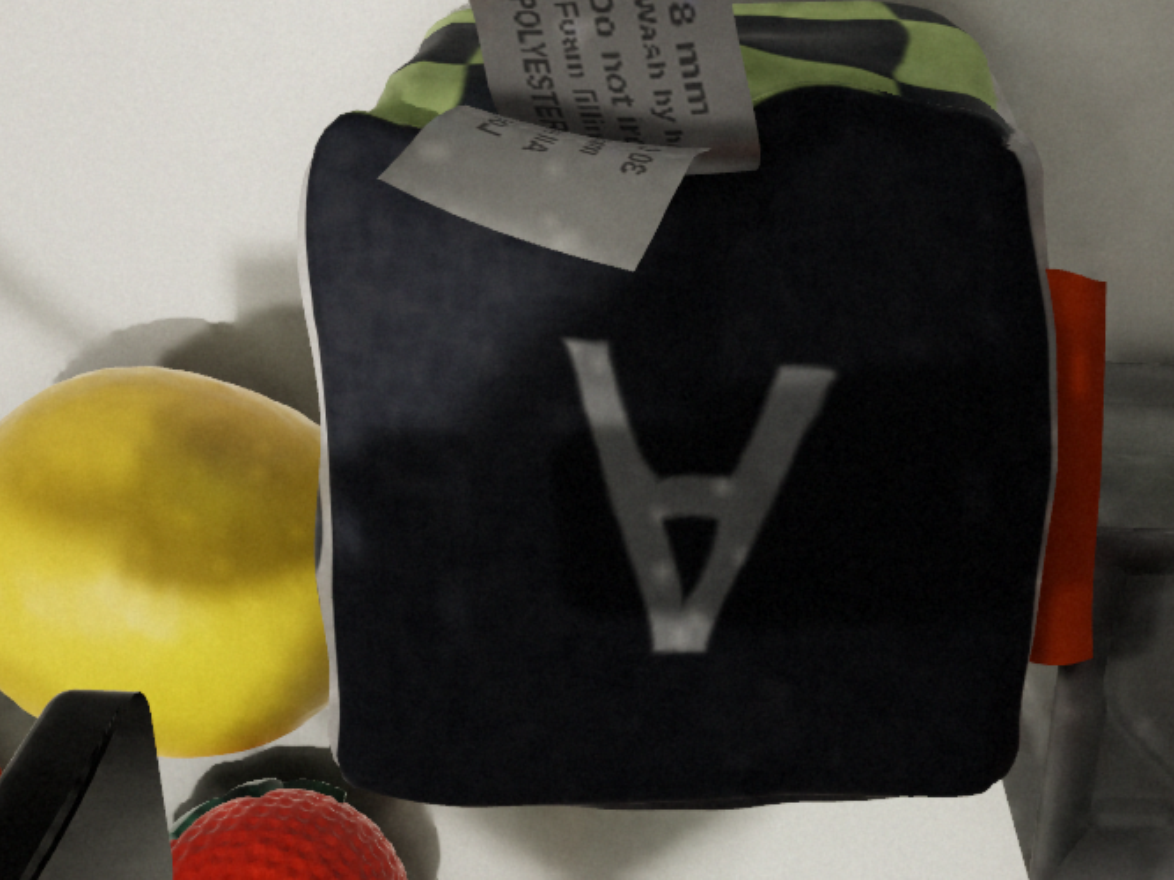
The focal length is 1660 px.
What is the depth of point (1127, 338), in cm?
25.1
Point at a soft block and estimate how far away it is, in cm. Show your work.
Pixel: (757, 305)
Opposite edges: (317, 386), (1105, 343)
Apparent span = √((1105 − 317)² + (386 − 343)²) = 789 px
Actual span ≈ 8.0 cm
Distance = focal length × actual span ÷ apparent span = 1660 × 8.0 ÷ 789 = 16.8 cm
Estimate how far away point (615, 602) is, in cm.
17.6
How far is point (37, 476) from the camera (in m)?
0.209
